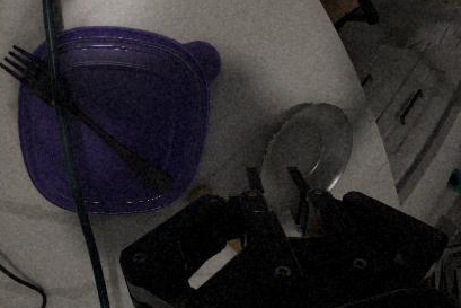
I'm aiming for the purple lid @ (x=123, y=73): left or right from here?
Left
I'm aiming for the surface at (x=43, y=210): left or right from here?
Left
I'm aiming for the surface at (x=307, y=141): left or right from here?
Right
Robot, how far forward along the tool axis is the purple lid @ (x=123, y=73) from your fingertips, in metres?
0.046m
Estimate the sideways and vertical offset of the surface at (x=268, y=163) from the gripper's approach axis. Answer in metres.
Right 0.019m and down 0.032m
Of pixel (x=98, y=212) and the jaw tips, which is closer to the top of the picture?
The jaw tips
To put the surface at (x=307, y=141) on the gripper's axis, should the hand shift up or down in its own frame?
Down
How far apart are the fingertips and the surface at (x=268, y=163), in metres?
0.119m
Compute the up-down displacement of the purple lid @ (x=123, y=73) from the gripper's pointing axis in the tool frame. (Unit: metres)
Up 0.070m
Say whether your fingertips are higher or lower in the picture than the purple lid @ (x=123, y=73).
Lower
